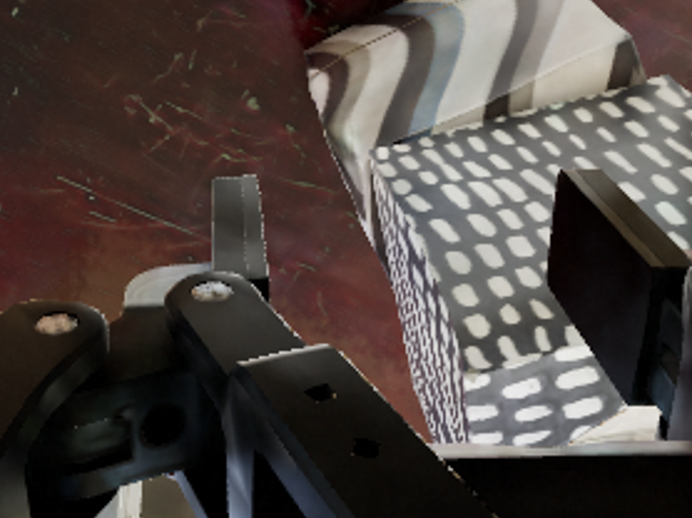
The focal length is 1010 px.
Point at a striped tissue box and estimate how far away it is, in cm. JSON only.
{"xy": [449, 68], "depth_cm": 38.9}
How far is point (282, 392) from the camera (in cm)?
9.5
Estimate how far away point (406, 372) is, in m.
0.572
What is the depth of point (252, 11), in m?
0.476
